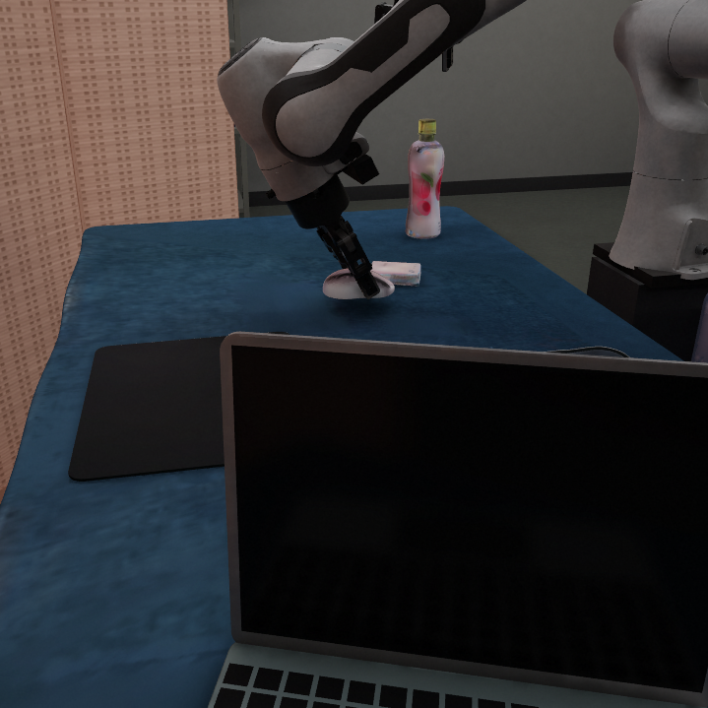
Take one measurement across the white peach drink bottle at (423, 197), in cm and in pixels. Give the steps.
Actual size ≈ 18.3 cm
Opposite edges: (422, 239), (426, 134)
Apparent size = √((426 − 422)² + (239 − 134)²) = 105 px
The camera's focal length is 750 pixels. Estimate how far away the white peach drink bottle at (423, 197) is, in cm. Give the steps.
Depth = focal length × actual size / apparent size = 750 × 18.3 / 105 = 130.7 cm
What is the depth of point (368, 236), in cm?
136.4
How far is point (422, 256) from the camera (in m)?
1.254
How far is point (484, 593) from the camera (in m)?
0.432
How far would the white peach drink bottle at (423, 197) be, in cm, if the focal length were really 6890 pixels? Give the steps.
Depth = focal length × actual size / apparent size = 6890 × 18.3 / 105 = 1200.8 cm
